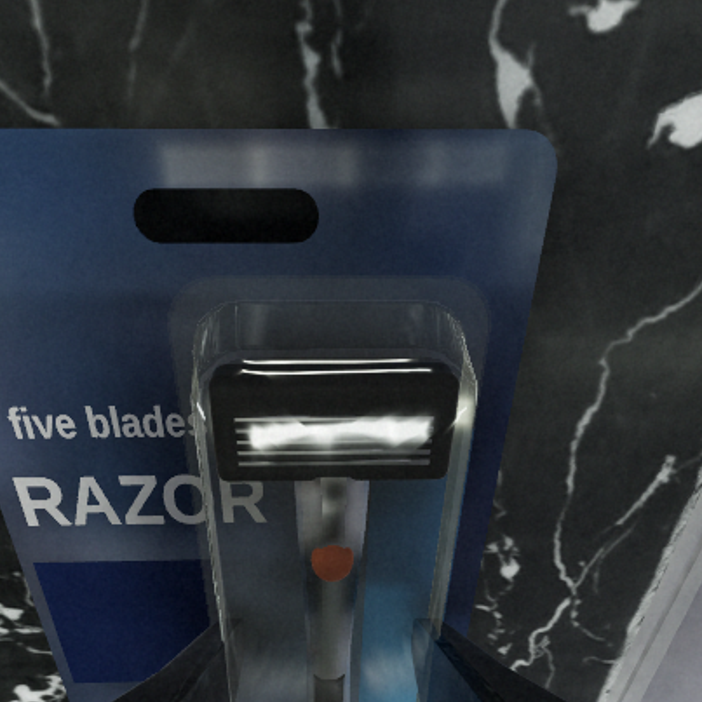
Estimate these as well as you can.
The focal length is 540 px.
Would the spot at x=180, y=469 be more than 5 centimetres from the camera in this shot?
yes
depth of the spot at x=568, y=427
It's roughly 16.1 centimetres from the lens.
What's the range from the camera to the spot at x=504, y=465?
Roughly 16.4 centimetres from the viewpoint.
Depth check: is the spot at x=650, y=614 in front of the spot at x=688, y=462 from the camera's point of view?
no
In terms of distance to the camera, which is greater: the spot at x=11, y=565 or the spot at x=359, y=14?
That would be the spot at x=11, y=565.
